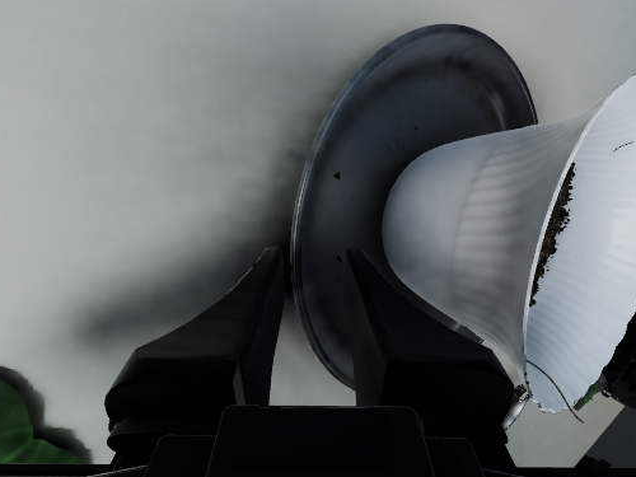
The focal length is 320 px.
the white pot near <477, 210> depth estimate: 11.4 cm
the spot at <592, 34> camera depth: 25.8 cm
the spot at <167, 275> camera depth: 11.9 cm
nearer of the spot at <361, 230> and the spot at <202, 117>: The spot at <202, 117>
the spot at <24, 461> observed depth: 10.2 cm
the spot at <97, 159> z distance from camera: 10.0 cm
